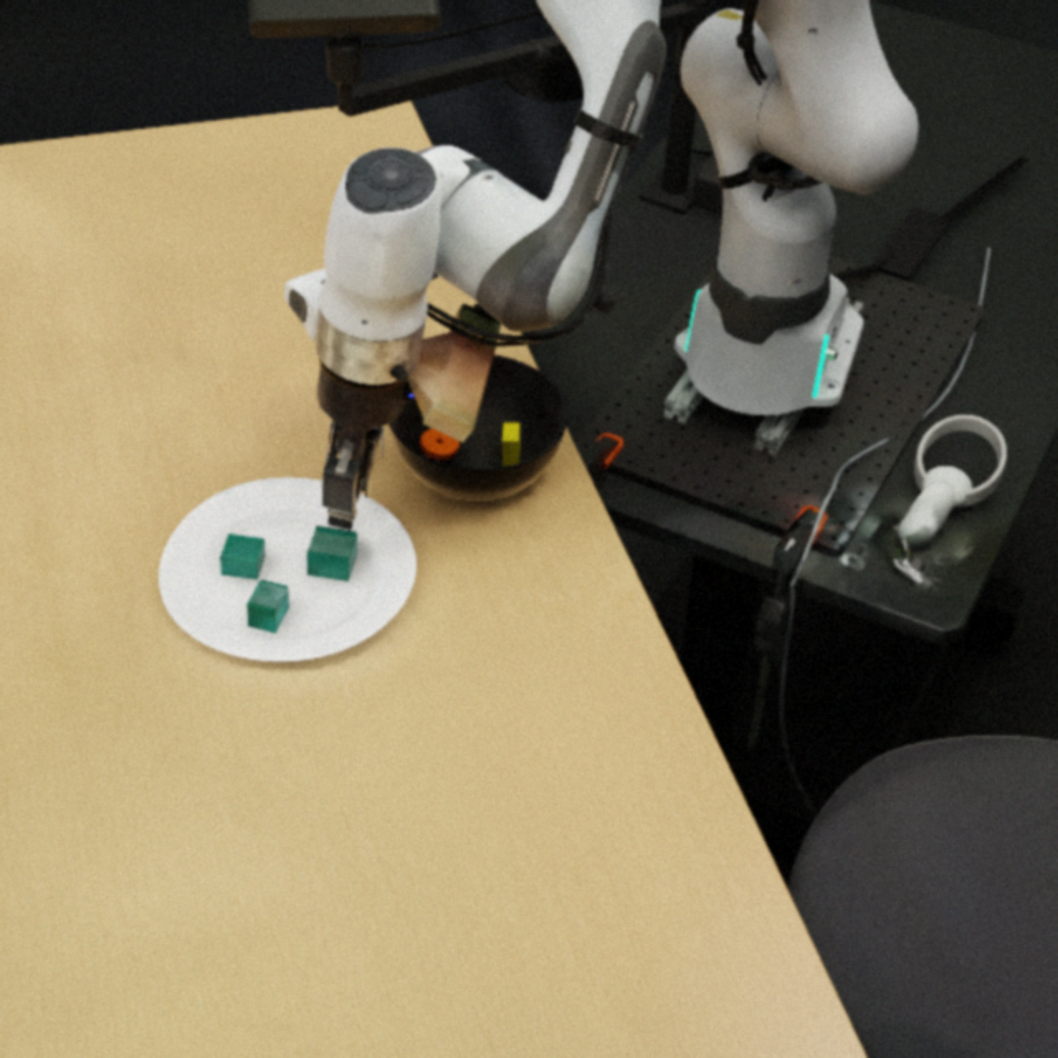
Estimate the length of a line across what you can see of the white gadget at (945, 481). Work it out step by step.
Physical span ≈ 8.1 cm
Edge pixels: (914, 474), (991, 493)
Span in pixels = √((991 − 914)² + (493 − 474)²) = 79 px
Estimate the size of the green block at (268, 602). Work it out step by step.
Physical span ≈ 4.3 cm
Edge pixels: (262, 629), (273, 582)
Span in pixels = √((273 − 262)² + (629 − 582)²) = 48 px
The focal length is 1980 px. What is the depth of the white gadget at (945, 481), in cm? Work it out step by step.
Distance from the camera = focal length × physical span / span in pixels = 1980 × 8.1 / 79 = 203.0 cm
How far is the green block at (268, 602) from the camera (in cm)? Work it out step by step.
Distance from the camera = focal length × physical span / span in pixels = 1980 × 4.3 / 48 = 177.4 cm
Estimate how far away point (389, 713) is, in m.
1.680
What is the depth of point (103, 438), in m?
1.912
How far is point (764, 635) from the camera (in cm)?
200.2
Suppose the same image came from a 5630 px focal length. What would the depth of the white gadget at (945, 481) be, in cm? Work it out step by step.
Distance from the camera = focal length × physical span / span in pixels = 5630 × 8.1 / 79 = 577.3 cm
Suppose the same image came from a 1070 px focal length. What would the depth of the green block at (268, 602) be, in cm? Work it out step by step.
Distance from the camera = focal length × physical span / span in pixels = 1070 × 4.3 / 48 = 95.9 cm
